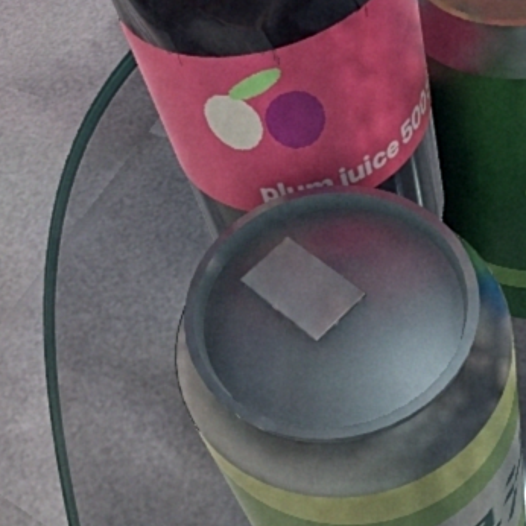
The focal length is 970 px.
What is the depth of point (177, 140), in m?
0.23
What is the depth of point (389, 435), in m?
0.17
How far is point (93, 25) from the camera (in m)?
1.12
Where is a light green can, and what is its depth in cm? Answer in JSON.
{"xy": [348, 430], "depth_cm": 16.7}
